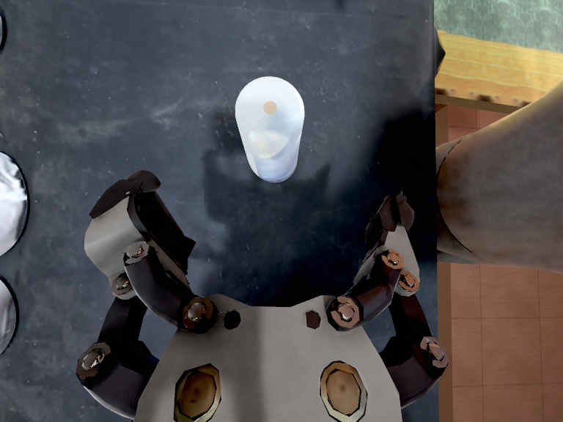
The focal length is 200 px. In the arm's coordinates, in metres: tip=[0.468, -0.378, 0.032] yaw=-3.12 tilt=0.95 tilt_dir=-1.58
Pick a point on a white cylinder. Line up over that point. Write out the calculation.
White cylinder: pixel (265, 100)
Spot straight below the gripper: (271, 200)
Error right in the picture ≈ -0.007 m
Error up in the picture ≈ 0.075 m
Picture right, in the arm's axes = (cos(yaw), sin(yaw)) = (cos(-3.12), sin(-3.12)) = (-1.000, -0.022)
Picture up, in the arm's axes = (-sin(yaw), cos(yaw)) = (0.022, -1.000)
Move = error right · picture right + error up · picture up = -0.007 · (-1.000, -0.022) + 0.075 · (0.022, -1.000) = (0.009, -0.075) m
Target = tip + move = (0.468, -0.378) + (0.009, -0.075) = (0.477, -0.453) m
Distance to move = √(0.009² + (-0.075)²) = 0.076 m
Lined up before the move (within 0.02 m)? 0.076 ≥ 0.02, so no
